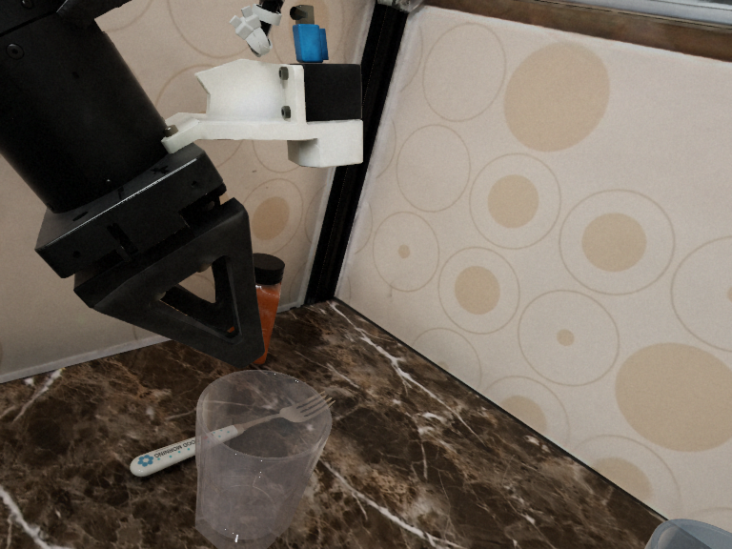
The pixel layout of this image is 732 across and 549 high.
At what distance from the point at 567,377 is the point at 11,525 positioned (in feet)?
1.622

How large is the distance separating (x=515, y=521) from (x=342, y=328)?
11.48 inches

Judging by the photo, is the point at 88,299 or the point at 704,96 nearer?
the point at 88,299

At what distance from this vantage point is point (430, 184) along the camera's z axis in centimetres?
61.3

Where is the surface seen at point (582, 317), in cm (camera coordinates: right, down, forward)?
(22.7, 4.5, 52.2)

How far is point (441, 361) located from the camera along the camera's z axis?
25.06 inches

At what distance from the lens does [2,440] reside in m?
0.348

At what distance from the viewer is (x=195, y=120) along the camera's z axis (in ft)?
0.647

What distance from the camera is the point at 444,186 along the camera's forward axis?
0.601 metres

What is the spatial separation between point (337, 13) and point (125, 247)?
1.552 feet

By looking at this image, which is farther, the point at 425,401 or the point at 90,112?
the point at 425,401

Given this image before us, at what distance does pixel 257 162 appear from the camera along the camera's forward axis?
56.8cm

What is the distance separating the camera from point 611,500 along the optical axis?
0.459m

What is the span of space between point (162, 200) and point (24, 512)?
25.9 centimetres

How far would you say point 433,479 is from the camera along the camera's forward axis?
1.388 feet

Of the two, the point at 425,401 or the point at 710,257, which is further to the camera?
the point at 425,401

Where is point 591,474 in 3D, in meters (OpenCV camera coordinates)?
(0.220, 0.195, 0.486)

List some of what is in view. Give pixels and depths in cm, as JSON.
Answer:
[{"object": "fork", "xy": [148, 461], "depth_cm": 35.2}]
